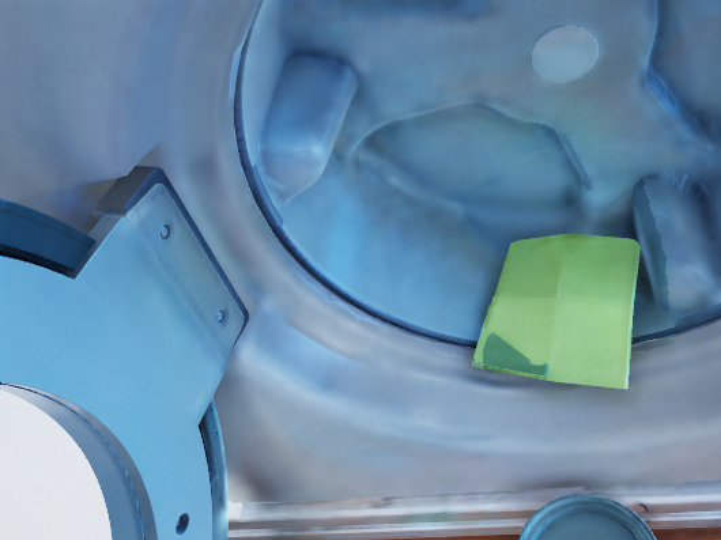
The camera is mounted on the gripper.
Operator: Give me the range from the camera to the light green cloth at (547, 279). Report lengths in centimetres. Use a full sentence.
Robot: The range from the camera to the light green cloth at (547, 279) is 32.1cm.
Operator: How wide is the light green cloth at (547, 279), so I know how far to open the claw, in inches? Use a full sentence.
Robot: The light green cloth at (547, 279) measures 2.5in across.
